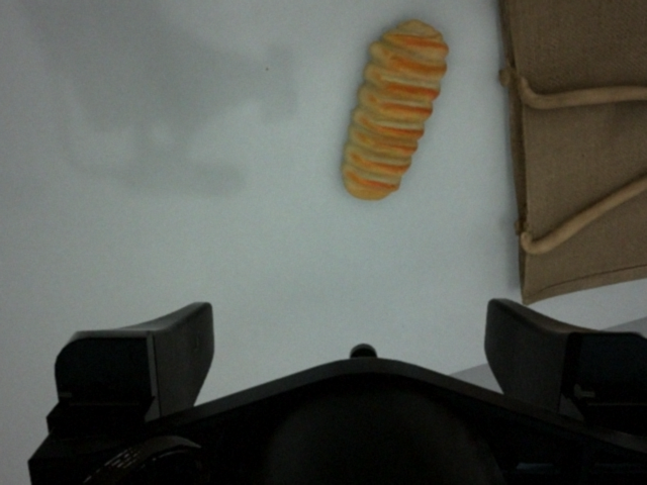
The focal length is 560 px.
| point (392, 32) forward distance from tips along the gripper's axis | 28.5 cm |
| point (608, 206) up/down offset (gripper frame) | down 2.7 cm |
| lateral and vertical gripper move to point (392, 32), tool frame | right 4.6 cm; up 12.7 cm |
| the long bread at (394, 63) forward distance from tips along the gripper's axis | 28.0 cm |
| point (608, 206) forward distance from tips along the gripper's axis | 34.0 cm |
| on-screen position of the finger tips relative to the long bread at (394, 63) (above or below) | below |
